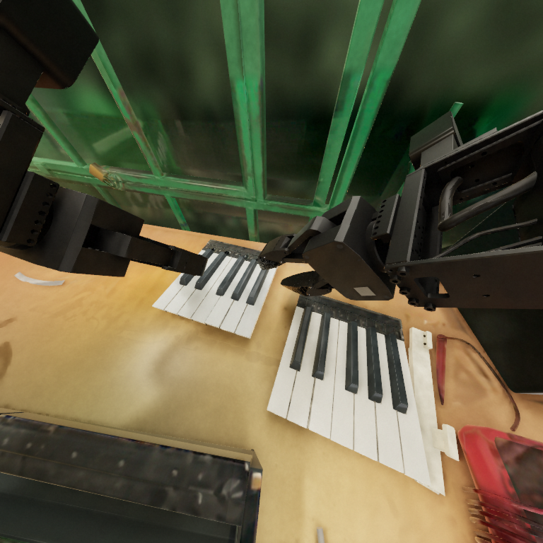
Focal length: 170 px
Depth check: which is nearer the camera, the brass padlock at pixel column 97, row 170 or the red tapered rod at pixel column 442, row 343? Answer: The red tapered rod is nearer the lens.
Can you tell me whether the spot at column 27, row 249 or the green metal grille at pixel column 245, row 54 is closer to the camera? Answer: The spot at column 27, row 249.
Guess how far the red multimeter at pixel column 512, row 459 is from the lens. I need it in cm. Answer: 16.0cm.
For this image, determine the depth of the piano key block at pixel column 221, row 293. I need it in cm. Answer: That's 27.5cm.
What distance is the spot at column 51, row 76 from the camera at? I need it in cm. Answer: 9.5cm.
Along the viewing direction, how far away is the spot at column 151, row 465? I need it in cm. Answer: Somewhere near 14.3cm.
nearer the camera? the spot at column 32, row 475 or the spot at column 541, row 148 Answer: Closer: the spot at column 541, row 148
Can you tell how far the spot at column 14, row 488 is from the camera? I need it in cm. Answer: Estimated at 16.3cm.
